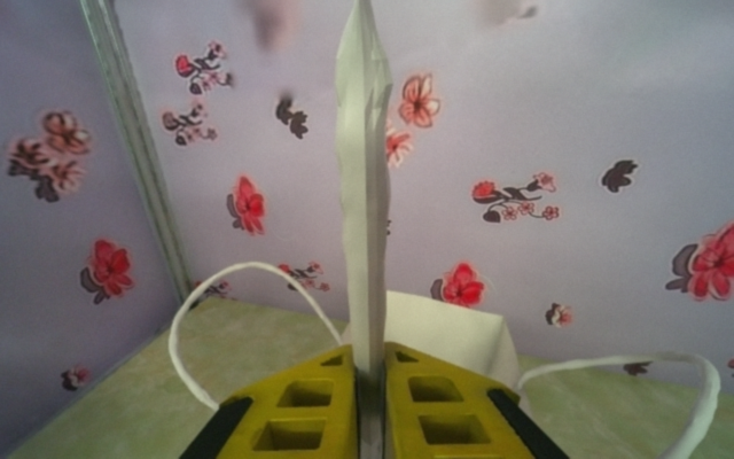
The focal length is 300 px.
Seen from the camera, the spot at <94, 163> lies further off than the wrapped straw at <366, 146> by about 0.48 m.
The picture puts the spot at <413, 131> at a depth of 0.44 m.
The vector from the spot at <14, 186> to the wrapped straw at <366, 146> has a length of 0.64 m.
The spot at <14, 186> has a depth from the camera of 0.43 m.
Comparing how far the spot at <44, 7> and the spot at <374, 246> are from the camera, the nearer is the spot at <374, 246>.
